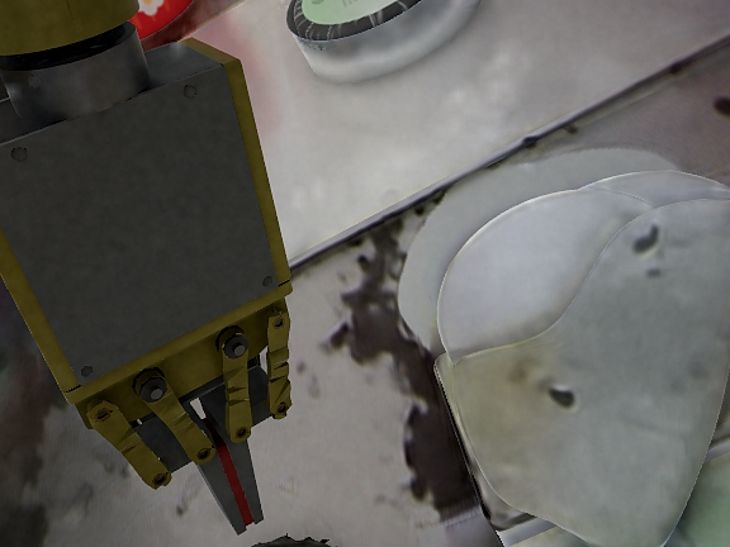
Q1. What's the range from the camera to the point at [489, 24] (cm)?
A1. 64.2 centimetres

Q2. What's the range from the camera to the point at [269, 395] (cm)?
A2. 30.2 centimetres

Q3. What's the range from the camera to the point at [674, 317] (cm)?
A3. 34.1 centimetres

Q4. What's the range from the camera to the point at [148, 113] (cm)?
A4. 21.4 centimetres

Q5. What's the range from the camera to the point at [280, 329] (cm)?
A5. 28.8 centimetres

